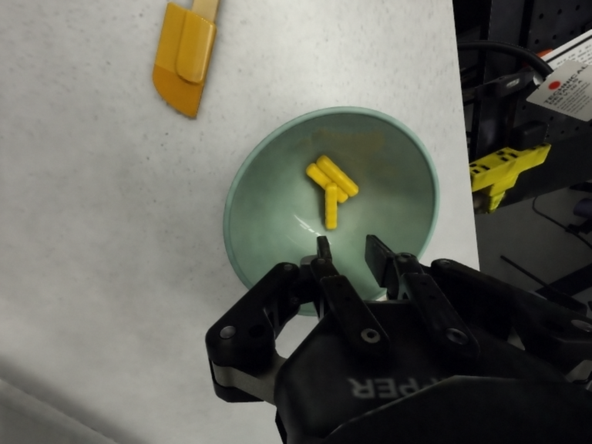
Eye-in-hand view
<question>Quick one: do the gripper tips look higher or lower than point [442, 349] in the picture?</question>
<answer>The gripper tips are higher in the picture.</answer>
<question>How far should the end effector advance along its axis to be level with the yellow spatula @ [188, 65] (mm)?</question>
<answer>The remaining forward travel before the fingers are even with the yellow spatula @ [188, 65] is 54 mm.</answer>
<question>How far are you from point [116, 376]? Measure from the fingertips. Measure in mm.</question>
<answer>Point [116, 376] lies roughly 350 mm from the fingertips.</answer>
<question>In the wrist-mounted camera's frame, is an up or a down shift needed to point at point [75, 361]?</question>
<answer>To aim directly at point [75, 361], the end effector must shift, in its own camera frame, down.</answer>
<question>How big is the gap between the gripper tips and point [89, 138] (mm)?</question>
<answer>The gap between the jaw tips and point [89, 138] is about 233 mm.</answer>
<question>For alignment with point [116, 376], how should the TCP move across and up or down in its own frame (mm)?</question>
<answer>To line the gripper up with point [116, 376] in its own frame, it should move 271 mm to the left and 214 mm down.</answer>
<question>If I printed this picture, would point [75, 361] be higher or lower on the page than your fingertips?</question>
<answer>Point [75, 361] is lower in the picture.</answer>
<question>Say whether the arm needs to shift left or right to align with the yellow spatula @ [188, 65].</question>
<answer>With respect to the fingers, the yellow spatula @ [188, 65] is located on the left.</answer>
